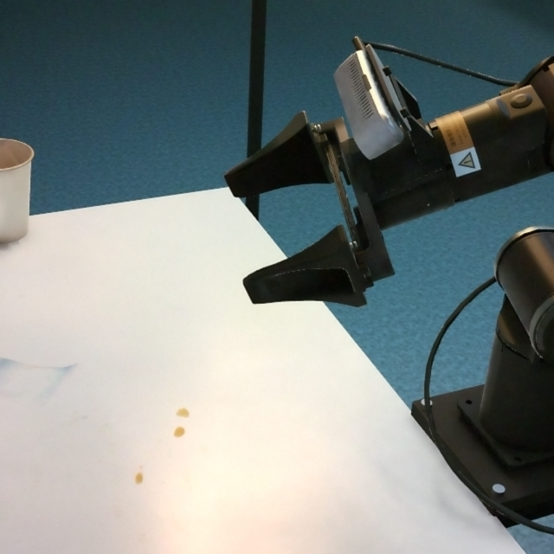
further back: the point at <463, 383> or the point at <411, 421>: the point at <463, 383>
measured depth of the point at <222, 483>: 735 millimeters
estimated depth of the point at <547, 333>: 669 millimeters
